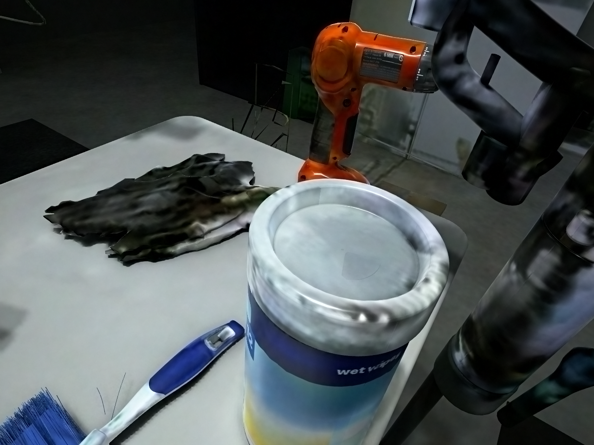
depth of the dark cylinder located at x=549, y=279 (inches): 12
measured depth of the orange drill located at x=342, y=51 (inches): 16
the black crumpled cloth located at x=190, y=214 z-depth (inches): 19
range to the surface at x=403, y=76 (inches): 16
range to the surface at x=159, y=323 (inches): 15
nearest pick (the surface at x=442, y=304, the surface at x=104, y=303): surface at x=104, y=303
